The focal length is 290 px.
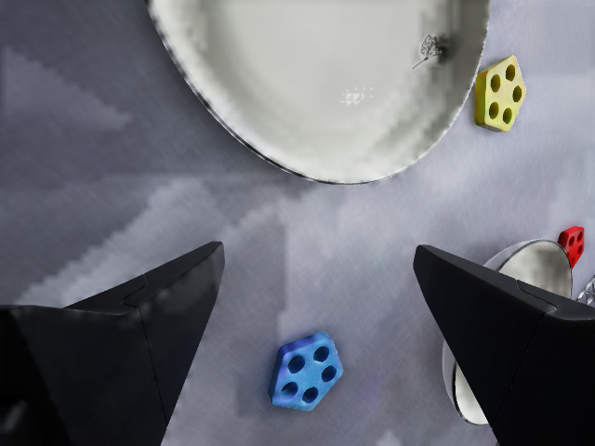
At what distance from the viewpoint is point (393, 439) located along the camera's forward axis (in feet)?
0.839

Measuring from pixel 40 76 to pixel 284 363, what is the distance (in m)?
0.179

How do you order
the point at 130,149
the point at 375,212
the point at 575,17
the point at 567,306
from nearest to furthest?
the point at 567,306 < the point at 130,149 < the point at 375,212 < the point at 575,17

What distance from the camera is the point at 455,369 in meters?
0.217

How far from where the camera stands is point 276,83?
5.41 inches

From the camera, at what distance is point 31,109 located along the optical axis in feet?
0.350

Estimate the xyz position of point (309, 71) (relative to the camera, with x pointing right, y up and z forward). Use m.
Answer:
(0.006, 0.077, 0.144)

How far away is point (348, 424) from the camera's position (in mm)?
224

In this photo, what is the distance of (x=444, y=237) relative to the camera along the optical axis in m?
0.230

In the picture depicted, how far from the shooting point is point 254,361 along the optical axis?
17.3cm

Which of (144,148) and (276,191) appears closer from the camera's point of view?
(144,148)

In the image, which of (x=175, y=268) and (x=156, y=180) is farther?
(x=156, y=180)

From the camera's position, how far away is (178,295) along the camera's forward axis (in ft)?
0.241

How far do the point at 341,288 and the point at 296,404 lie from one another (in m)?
0.080

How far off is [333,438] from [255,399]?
0.285ft

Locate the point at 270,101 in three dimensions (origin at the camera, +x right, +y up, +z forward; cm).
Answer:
(-1.3, 5.8, 13.6)

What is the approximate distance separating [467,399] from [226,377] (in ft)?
0.767
